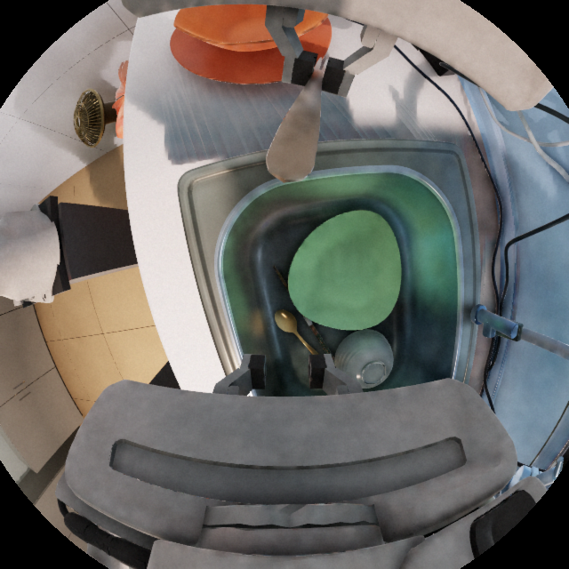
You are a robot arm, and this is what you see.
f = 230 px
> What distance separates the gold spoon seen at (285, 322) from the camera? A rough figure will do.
47 centimeters
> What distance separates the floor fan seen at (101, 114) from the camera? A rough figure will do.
47 centimeters
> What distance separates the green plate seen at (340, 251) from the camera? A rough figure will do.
43 centimeters
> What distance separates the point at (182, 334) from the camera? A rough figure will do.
29 centimeters
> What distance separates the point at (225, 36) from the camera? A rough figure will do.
18 centimeters
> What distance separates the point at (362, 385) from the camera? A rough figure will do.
42 centimeters
